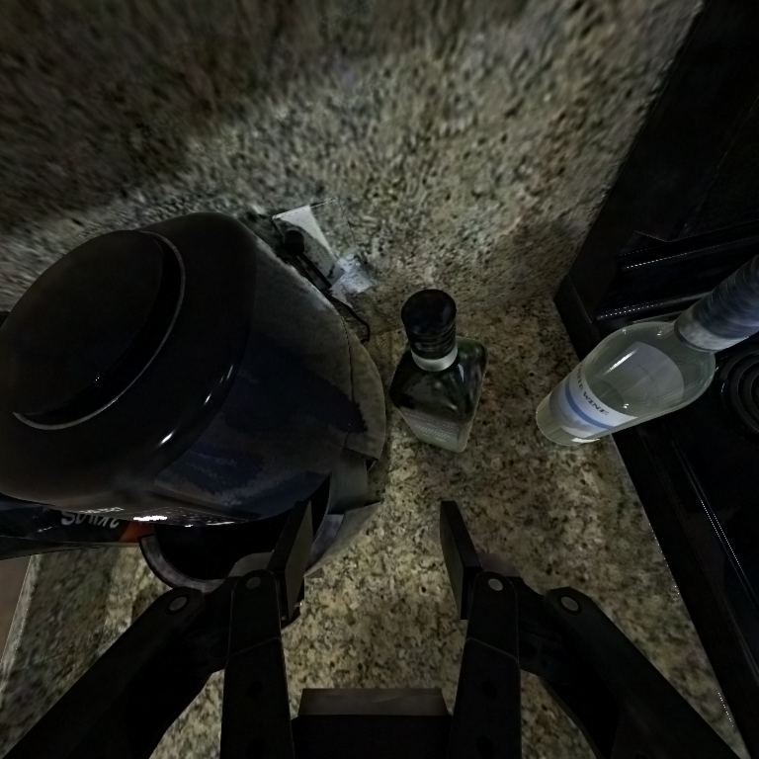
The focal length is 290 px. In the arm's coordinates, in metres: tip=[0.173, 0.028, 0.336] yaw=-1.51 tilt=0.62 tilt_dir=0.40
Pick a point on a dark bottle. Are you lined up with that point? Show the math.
Dark bottle: at (434, 385)
Where the gripper would land, going straight down: (428, 497)
Error right in the image ≈ 0.029 m
Error up in the image ≈ 0.082 m
Image right, in the arm's axes = (cos(yaw), sin(yaw)) = (cos(-1.51), sin(-1.51)) = (0.061, -0.998)
Image up, in the arm's axes = (-sin(yaw), cos(yaw)) = (0.998, 0.061)
Move = error right * image right + error up * image up = 0.029 * (0.061, -0.998) + 0.082 * (0.998, 0.061) = (0.084, -0.024) m
New position = tip + move = (0.173, 0.028) + (0.084, -0.024) = (0.257, 0.004) m
Length of the move = sqrt(0.084^2 + (-0.024)^2) = 0.087 m
Lined up (within 0.02 m)? 0.087 >= 0.02, so no
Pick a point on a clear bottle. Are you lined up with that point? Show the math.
Clear bottle: at (607, 400)
Where the gripper would land, going straight down: (428, 497)
Error right in the image ≈ 0.165 m
Error up in the image ≈ 0.078 m
Image right, in the arm's axes = (cos(yaw), sin(yaw)) = (cos(-1.51), sin(-1.51)) = (0.061, -0.998)
Image up, in the arm's axes = (-sin(yaw), cos(yaw)) = (0.998, 0.061)
Move = error right * image right + error up * image up = 0.165 * (0.061, -0.998) + 0.078 * (0.998, 0.061) = (0.088, -0.160) m
New position = tip + move = (0.173, 0.028) + (0.088, -0.160) = (0.261, -0.132) m
Length of the move = sqrt(0.088^2 + (-0.160)^2) = 0.183 m
Lined up (within 0.02 m)? 0.183 >= 0.02, so no
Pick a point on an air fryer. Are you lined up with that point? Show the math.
Air fryer: at (134, 336)
Where the gripper would land, going straight down: (428, 497)
Error right in the image ≈ -0.133 m
Error up in the image ≈ 0.092 m
Image right, in the arm's axes = (cos(yaw), sin(yaw)) = (cos(-1.51), sin(-1.51)) = (0.061, -0.998)
Image up, in the arm's axes = (-sin(yaw), cos(yaw)) = (0.998, 0.061)
Move = error right * image right + error up * image up = -0.133 * (0.061, -0.998) + 0.092 * (0.998, 0.061) = (0.084, 0.138) m
New position = tip + move = (0.173, 0.028) + (0.084, 0.138) = (0.257, 0.166) m
Length of the move = sqrt(0.084^2 + 0.138^2) = 0.162 m
Lined up (within 0.02 m)? 0.162 >= 0.02, so no
